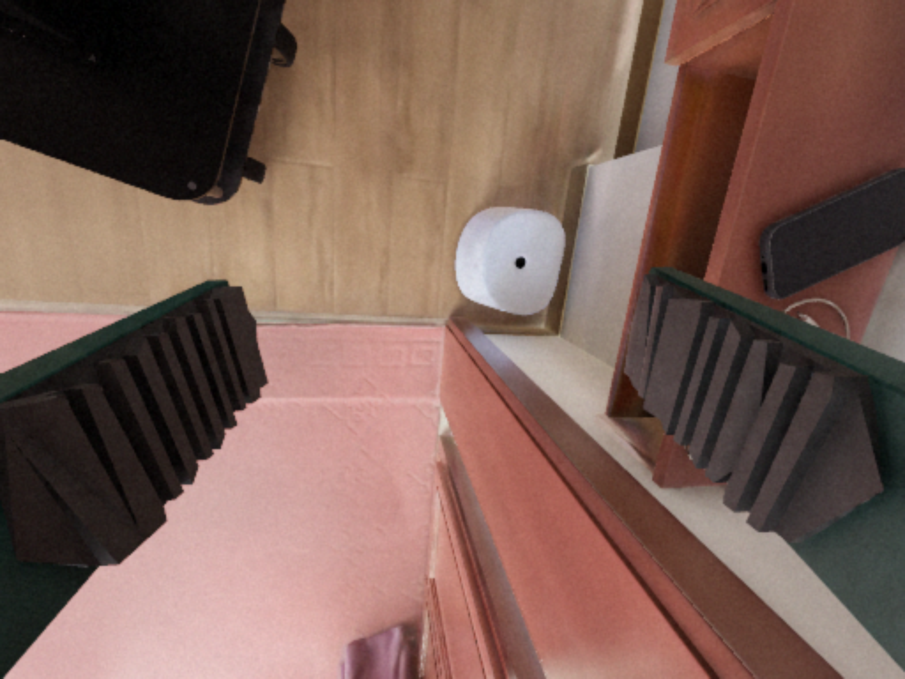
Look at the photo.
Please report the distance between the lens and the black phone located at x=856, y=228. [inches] 14.9 inches.
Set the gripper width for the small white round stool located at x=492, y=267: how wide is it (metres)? 0.290 metres.
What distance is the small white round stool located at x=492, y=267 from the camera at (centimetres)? 90.6 centimetres.
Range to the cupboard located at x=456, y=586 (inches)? 35.8 inches.
